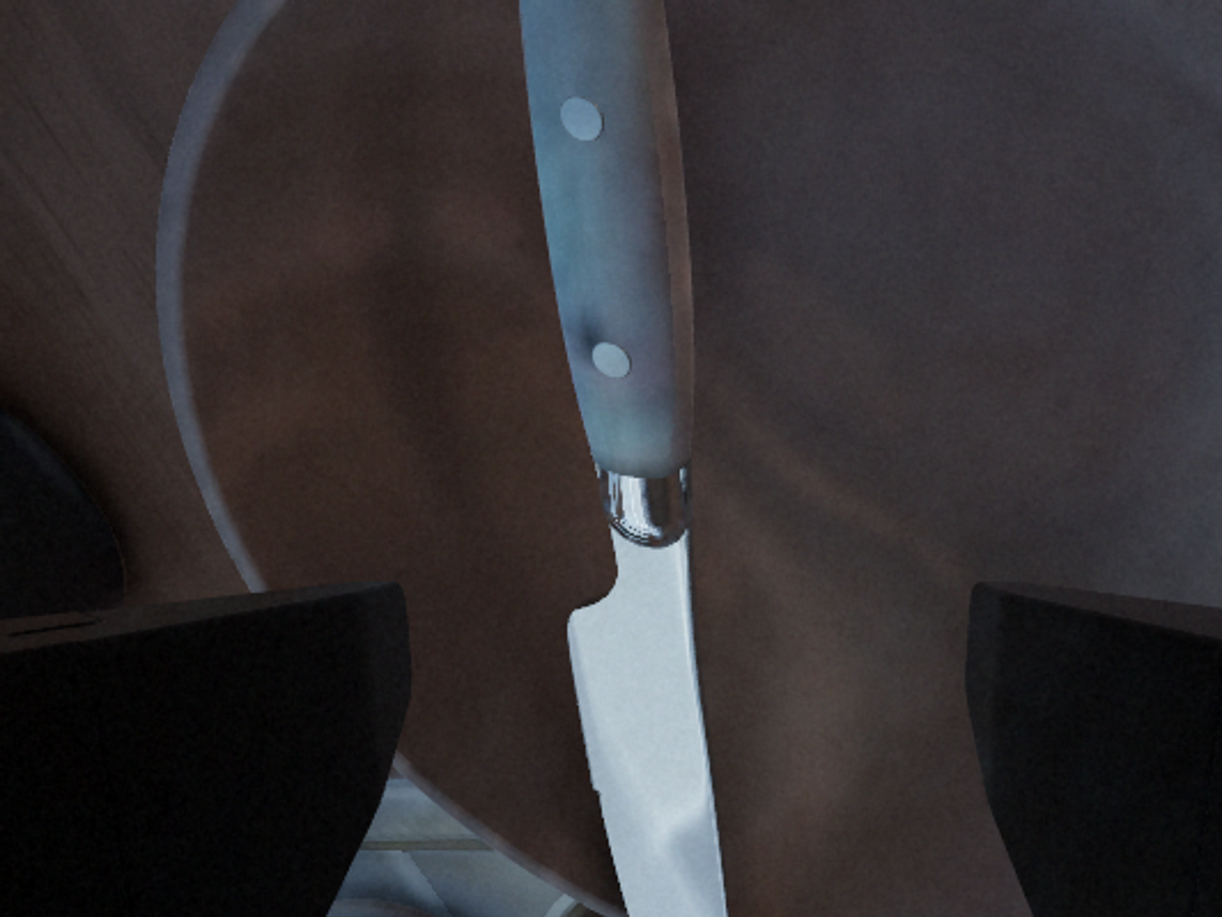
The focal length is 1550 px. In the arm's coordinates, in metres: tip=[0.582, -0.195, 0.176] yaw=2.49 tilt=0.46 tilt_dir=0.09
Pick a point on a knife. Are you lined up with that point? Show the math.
Knife: pixel (609, 299)
Where the gripper would land: (1028, 39)
Error right in the image: about -0.030 m
Error up in the image: about -0.003 m
Image right, in the arm's axes = (cos(yaw), sin(yaw)) = (cos(2.49), sin(2.49)) = (-0.795, 0.606)
Image up, in the arm's axes = (-sin(yaw), cos(yaw)) = (-0.606, -0.795)
Move = error right * image right + error up * image up = -0.030 * (-0.795, 0.606) + (-0.003) * (-0.606, -0.795) = (0.026, -0.016) m
Target = tip + move = (0.582, -0.195) + (0.026, -0.016) = (0.608, -0.211) m
Length of the move = sqrt(0.026^2 + (-0.016)^2) = 0.031 m
Lined up (within 0.02 m)? 0.031 >= 0.02, so no
